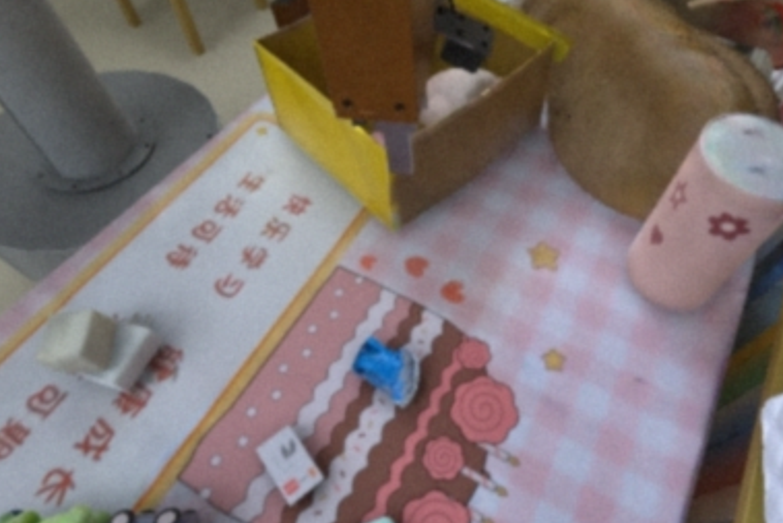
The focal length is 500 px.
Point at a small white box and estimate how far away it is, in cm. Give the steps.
Location: (277, 451)
Opposite edges: (271, 438), (307, 492)
Apparent size = sqrt((307 - 271)**2 + (492 - 438)**2) = 65 px
Real size ~ 4.8 cm
Distance = focal length * real size / apparent size = 500 * 4.8 / 65 = 36.9 cm
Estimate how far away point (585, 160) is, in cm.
51.4
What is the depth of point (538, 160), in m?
0.57
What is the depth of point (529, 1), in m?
0.64
